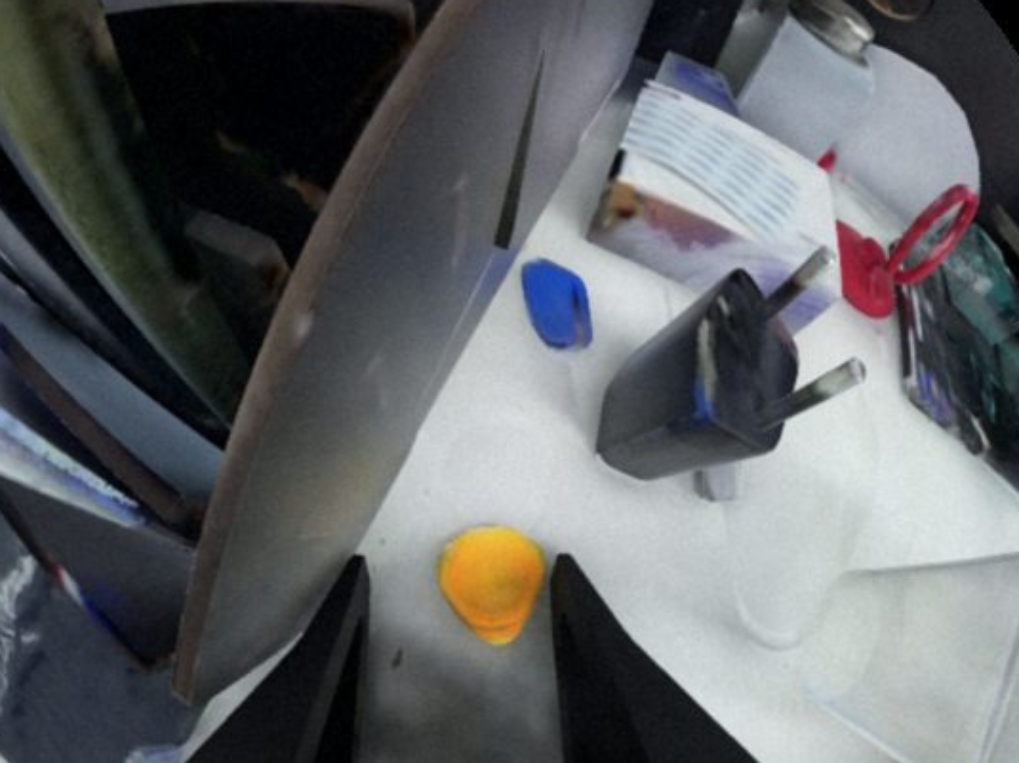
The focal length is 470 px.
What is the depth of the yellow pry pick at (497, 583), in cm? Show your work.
Real size: about 3.0 cm
Edge pixels: (439, 554), (537, 603)
Apparent size = sqrt((537 - 439)^2 + (603 - 554)^2) = 110 px
Distance from the camera = focal length * real size / apparent size = 470 * 3.0 / 110 = 12.8 cm
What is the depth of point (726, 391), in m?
0.078
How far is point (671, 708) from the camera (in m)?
0.064
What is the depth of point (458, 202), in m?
0.056
